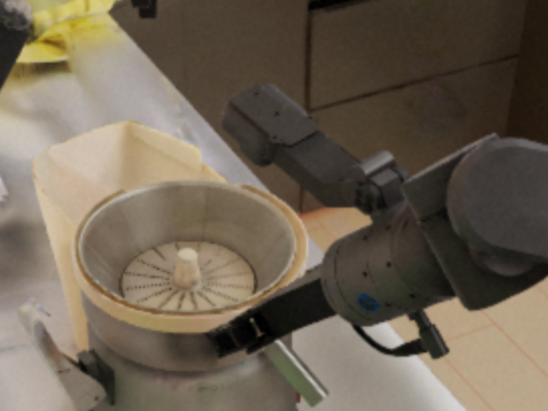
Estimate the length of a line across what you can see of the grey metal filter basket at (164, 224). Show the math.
Actual span ≈ 18.2 cm
Opposite edges: (79, 246), (296, 246)
Span in pixels = 296 − 79 = 217 px
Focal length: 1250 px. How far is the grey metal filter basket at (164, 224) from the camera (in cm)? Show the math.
Depth = focal length × actual span ÷ span in pixels = 1250 × 18.2 ÷ 217 = 104.8 cm
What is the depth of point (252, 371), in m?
1.044
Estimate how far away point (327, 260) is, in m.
0.743
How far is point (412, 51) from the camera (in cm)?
274.9
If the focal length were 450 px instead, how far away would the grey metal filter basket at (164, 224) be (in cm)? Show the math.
Depth = focal length × actual span ÷ span in pixels = 450 × 18.2 ÷ 217 = 37.7 cm
